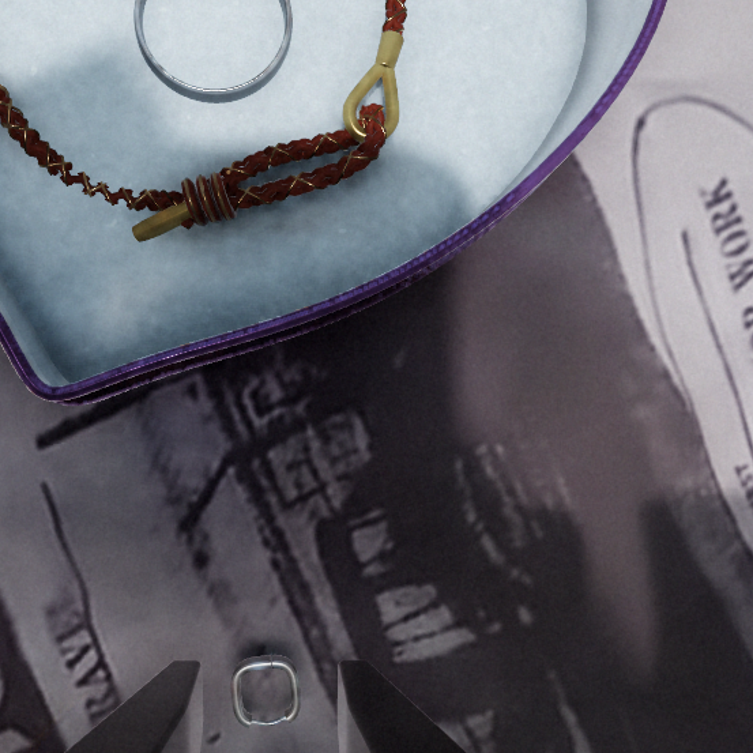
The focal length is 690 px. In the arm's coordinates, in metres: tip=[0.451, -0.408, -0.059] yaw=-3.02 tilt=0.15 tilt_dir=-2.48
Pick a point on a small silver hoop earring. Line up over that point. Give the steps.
Small silver hoop earring: pixel (236, 691)
Spot straight below the gripper: (264, 668)
Error right in the picture ~ -0.004 m
Error up in the picture ~ -0.003 m
Picture right, in the arm's axes = (cos(yaw), sin(yaw)) = (cos(-3.02), sin(-3.02)) = (-0.993, -0.121)
Picture up, in the arm's axes = (-sin(yaw), cos(yaw)) = (0.121, -0.993)
Move = error right * picture right + error up * picture up = -0.004 * (-0.993, -0.121) + (-0.003) * (0.121, -0.993) = (0.004, 0.003) m
Target = tip + move = (0.451, -0.408) + (0.004, 0.003) = (0.455, -0.405) m
Length of the move = sqrt(0.004**2 + 0.003**2) = 0.005 m
Lined up already (within 0.02 m)? 0.005 < 0.02, so yes
